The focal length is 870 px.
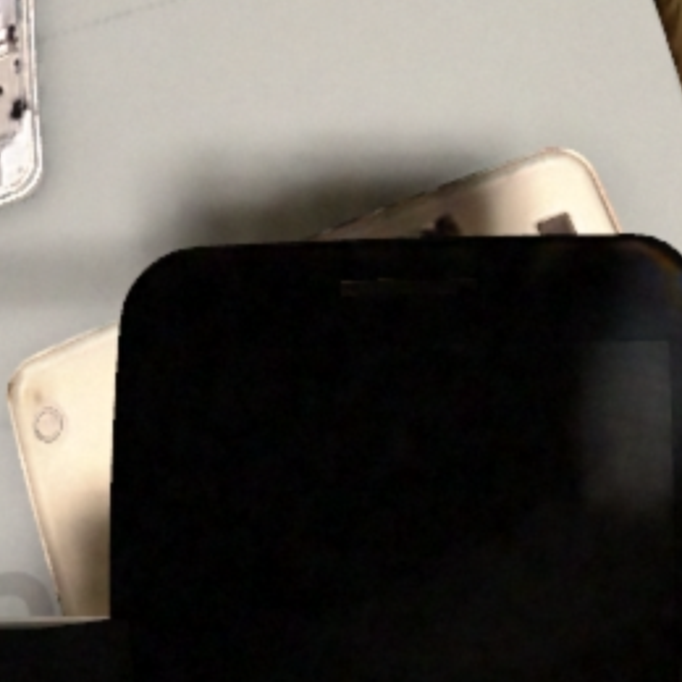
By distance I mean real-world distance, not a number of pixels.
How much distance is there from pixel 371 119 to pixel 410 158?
13 millimetres

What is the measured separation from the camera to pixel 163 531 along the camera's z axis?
0.270ft

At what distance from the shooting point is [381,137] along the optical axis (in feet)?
0.603

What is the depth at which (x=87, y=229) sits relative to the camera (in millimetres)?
193

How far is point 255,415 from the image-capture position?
8.4 centimetres

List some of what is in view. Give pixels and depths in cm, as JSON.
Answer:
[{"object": "black phone", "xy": [423, 512], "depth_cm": 8.0}]

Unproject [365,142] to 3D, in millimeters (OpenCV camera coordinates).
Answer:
(5, -43, 184)

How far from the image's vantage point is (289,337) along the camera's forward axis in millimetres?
85

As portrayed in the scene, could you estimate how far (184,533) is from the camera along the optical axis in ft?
0.269

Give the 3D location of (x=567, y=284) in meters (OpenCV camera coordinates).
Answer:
(0.022, -0.006, 0.083)

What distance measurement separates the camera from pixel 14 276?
194 millimetres

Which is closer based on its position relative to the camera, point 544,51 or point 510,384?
point 510,384

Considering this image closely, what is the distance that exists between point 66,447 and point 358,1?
0.391 feet

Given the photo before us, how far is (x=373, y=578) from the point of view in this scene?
79 millimetres

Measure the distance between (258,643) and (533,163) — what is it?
0.125m

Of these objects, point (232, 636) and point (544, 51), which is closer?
point (232, 636)

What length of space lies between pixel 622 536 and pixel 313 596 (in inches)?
1.17
